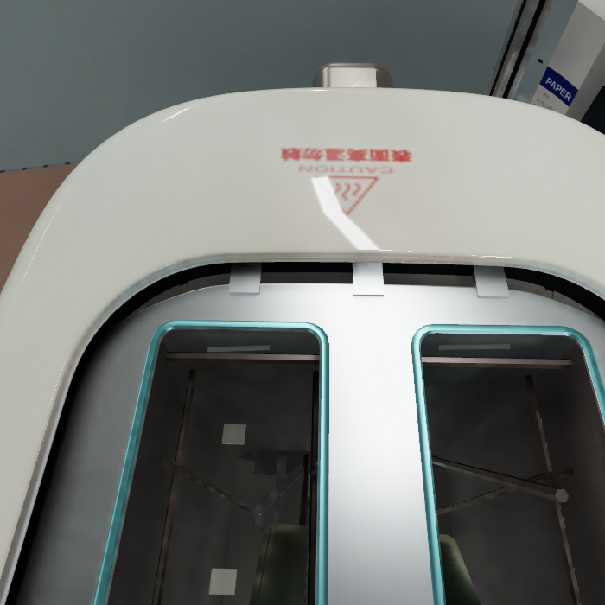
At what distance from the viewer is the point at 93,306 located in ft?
0.244

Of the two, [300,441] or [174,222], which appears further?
[300,441]

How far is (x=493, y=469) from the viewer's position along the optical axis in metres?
0.125

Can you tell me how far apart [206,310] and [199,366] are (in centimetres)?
2.4

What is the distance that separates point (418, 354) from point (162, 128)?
0.066 metres

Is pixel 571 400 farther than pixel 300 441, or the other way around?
pixel 300 441

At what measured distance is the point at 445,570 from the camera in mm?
73

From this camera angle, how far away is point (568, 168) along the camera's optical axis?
8.5cm

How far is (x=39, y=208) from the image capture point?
84.1 cm

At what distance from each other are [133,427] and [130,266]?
2.5cm

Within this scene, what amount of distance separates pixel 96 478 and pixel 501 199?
0.078m

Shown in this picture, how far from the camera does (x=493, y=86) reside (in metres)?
0.866

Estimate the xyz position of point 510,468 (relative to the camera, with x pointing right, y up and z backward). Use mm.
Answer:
(50, -39, -114)

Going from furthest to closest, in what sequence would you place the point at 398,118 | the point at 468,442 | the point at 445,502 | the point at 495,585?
the point at 445,502 → the point at 468,442 → the point at 495,585 → the point at 398,118

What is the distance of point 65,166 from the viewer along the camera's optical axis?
885 mm

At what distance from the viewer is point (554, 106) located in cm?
83.2

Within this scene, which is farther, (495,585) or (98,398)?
(495,585)

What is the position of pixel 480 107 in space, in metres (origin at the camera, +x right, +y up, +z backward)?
(0.037, 0.040, -0.094)

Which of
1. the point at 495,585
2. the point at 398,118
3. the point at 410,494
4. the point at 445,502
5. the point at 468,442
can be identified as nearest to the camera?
the point at 410,494

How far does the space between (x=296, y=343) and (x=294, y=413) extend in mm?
50

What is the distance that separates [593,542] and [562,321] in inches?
1.46

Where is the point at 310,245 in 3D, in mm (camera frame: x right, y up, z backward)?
(1, 10, -79)

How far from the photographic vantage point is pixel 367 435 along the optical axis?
0.229 ft
